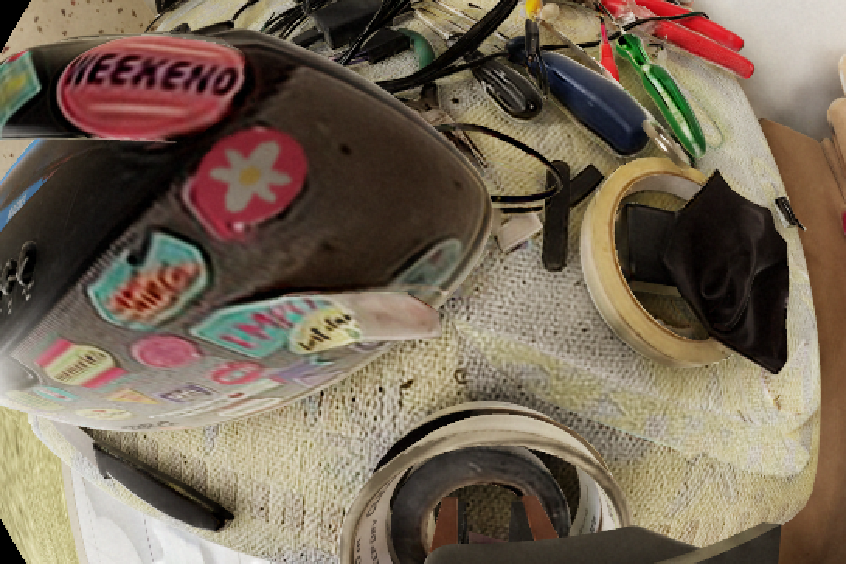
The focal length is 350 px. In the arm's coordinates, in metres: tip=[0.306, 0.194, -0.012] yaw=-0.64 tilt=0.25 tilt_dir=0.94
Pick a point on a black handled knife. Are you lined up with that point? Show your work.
Black handled knife: pixel (154, 488)
Where the gripper would land: (480, 487)
Offset right in the picture ~ -0.170 m
Offset up in the picture ~ -0.026 m
Picture right, in the arm's axes = (cos(yaw), sin(yaw)) = (cos(-0.64), sin(-0.64)) = (0.802, -0.597)
Picture up, in the arm's axes = (-sin(yaw), cos(yaw)) = (0.597, 0.802)
Move = offset right * picture right + offset up * picture up = -0.170 * (0.802, -0.597) + (-0.026) * (0.597, 0.802) = (-0.152, 0.081) m
Target = tip + move = (0.306, 0.194) + (-0.152, 0.081) = (0.154, 0.275) m
Length of the move = sqrt((-0.152)**2 + 0.081**2) = 0.172 m
Lined up (within 0.02 m)? 0.172 >= 0.02, so no
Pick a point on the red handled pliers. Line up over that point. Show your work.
Red handled pliers: pixel (708, 41)
Where the gripper would land: (480, 487)
Offset right in the picture ~ 0.182 m
Offset up in the picture ~ 0.273 m
Picture right, in the arm's axes = (cos(yaw), sin(yaw)) = (cos(-0.64), sin(-0.64)) = (0.802, -0.597)
Picture up, in the arm's axes = (-sin(yaw), cos(yaw)) = (0.597, 0.802)
Move = offset right * picture right + offset up * picture up = 0.182 * (0.802, -0.597) + 0.273 * (0.597, 0.802) = (0.309, 0.110) m
Target = tip + move = (0.306, 0.194) + (0.309, 0.110) = (0.615, 0.304) m
Length of the move = sqrt(0.309**2 + 0.110**2) = 0.328 m
Lined up already (within 0.02 m)? 0.328 >= 0.02, so no
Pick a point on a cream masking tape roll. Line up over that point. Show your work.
Cream masking tape roll: pixel (618, 184)
Where the gripper would land: (480, 487)
Offset right in the picture ~ 0.067 m
Offset up in the picture ~ 0.132 m
Picture right, in the arm's axes = (cos(yaw), sin(yaw)) = (cos(-0.64), sin(-0.64)) = (0.802, -0.597)
Picture up, in the arm's axes = (-sin(yaw), cos(yaw)) = (0.597, 0.802)
Move = offset right * picture right + offset up * picture up = 0.067 * (0.802, -0.597) + 0.132 * (0.597, 0.802) = (0.133, 0.066) m
Target = tip + move = (0.306, 0.194) + (0.133, 0.066) = (0.439, 0.260) m
Length of the move = sqrt(0.133**2 + 0.066**2) = 0.148 m
Lined up already (within 0.02 m)? 0.148 >= 0.02, so no
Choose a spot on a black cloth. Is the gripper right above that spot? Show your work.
Black cloth: pixel (719, 283)
Where the gripper would land: (480, 487)
Offset right in the picture ~ 0.097 m
Offset up in the picture ~ 0.079 m
Picture right, in the arm's axes = (cos(yaw), sin(yaw)) = (cos(-0.64), sin(-0.64)) = (0.802, -0.597)
Picture up, in the arm's axes = (-sin(yaw), cos(yaw)) = (0.597, 0.802)
Move = offset right * picture right + offset up * picture up = 0.097 * (0.802, -0.597) + 0.079 * (0.597, 0.802) = (0.125, 0.005) m
Target = tip + move = (0.306, 0.194) + (0.125, 0.005) = (0.431, 0.199) m
Length of the move = sqrt(0.125**2 + 0.005**2) = 0.125 m
Lined up (within 0.02 m)? 0.125 >= 0.02, so no
